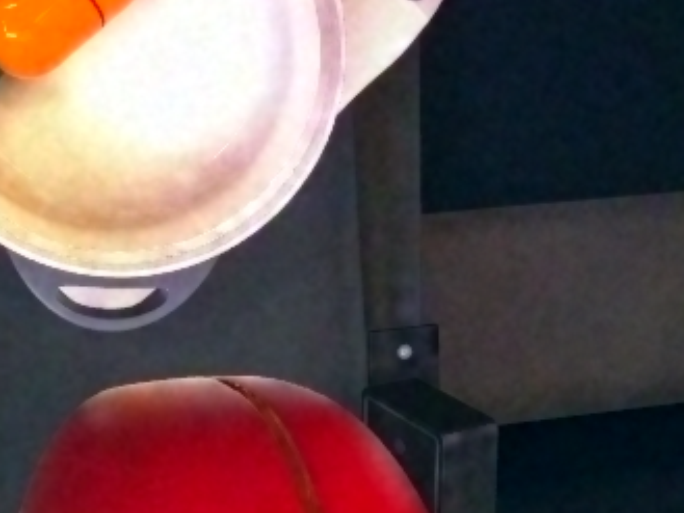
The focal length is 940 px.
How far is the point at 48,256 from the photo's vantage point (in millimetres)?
237

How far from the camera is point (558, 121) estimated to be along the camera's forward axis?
0.522 metres

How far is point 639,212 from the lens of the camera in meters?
0.654

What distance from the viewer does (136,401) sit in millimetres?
109

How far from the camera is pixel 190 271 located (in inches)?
10.11

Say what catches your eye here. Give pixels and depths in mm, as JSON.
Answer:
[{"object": "orange carrot", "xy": [21, 13], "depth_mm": 236}]

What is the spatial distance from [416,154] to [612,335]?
35.3 centimetres

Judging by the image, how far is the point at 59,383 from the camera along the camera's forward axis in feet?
1.113

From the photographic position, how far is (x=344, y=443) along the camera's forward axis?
0.102 metres

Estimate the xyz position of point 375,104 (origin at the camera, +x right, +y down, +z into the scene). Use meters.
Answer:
(0.012, -0.057, 0.352)

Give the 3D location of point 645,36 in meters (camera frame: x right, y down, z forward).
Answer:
(0.161, -0.120, 0.526)

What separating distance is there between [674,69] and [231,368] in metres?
0.318

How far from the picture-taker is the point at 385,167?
35.9 centimetres

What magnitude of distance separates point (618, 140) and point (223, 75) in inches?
12.03
